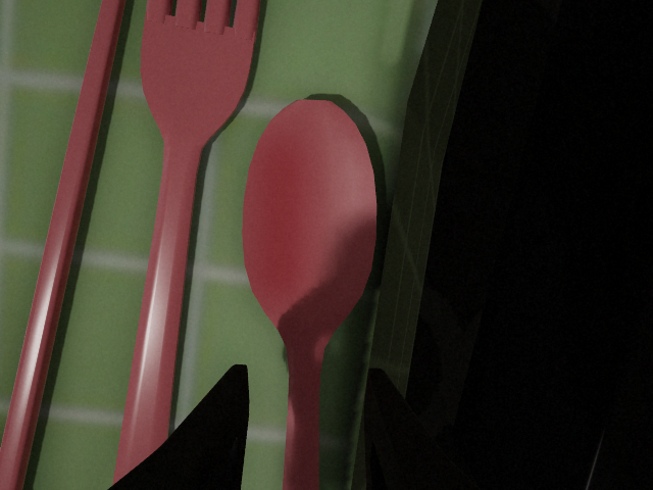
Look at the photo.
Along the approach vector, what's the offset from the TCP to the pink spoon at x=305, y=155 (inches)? 1.3 inches along the approach axis.
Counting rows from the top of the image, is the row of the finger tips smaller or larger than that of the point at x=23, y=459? The row number is smaller for the finger tips.
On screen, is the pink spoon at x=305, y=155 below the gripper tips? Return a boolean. False.
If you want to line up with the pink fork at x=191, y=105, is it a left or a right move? For the pink fork at x=191, y=105, it's left.
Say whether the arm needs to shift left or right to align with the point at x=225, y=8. The answer is left.
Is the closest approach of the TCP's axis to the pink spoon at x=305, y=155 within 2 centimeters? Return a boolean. False
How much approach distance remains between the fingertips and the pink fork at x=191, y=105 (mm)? It's 38 millimeters.
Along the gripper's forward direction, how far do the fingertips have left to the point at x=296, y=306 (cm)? 2.0 centimeters from the fingertips.
